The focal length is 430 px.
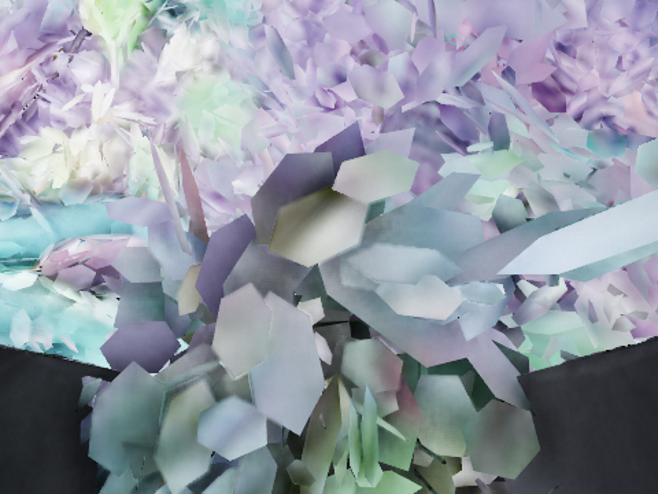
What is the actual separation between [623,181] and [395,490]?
0.16 metres

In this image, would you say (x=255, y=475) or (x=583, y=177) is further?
(x=583, y=177)

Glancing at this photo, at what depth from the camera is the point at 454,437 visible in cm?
7.9

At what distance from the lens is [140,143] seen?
0.16 meters

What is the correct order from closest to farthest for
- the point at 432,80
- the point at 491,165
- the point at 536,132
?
the point at 432,80 → the point at 491,165 → the point at 536,132

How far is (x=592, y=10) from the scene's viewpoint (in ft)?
0.60

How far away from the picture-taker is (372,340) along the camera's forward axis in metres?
0.07

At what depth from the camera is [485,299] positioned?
0.210 ft

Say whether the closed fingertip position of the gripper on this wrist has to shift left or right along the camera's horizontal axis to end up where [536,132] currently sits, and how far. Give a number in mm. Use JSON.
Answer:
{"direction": "right", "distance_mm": 85}

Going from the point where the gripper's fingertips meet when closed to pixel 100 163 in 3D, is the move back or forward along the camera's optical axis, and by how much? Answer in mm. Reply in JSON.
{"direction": "forward", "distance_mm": 80}

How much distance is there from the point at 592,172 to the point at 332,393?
0.542 feet

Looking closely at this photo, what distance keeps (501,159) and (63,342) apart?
0.18 meters

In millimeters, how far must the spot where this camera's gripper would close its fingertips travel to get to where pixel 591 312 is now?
116

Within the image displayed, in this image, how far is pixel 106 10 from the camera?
0.16 meters

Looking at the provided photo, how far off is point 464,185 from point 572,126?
132mm

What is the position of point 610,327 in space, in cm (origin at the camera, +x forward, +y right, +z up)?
(15.8, 10.5, -3.0)

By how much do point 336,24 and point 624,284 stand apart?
0.453 feet

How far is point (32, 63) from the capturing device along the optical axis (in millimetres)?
180

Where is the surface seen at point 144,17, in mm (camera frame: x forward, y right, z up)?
(172, -72, 90)

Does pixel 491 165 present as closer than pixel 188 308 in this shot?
No

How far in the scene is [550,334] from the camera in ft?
0.55

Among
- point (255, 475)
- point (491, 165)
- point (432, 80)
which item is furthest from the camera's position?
point (491, 165)

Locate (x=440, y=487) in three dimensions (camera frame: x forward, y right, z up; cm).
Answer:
(9.0, 2.3, -5.0)

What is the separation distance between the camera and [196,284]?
6.9 cm

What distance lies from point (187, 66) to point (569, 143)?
159mm

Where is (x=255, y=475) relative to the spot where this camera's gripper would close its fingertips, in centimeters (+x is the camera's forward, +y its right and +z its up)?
(-3.8, -1.1, -0.2)

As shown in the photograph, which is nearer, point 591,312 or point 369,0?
point 591,312
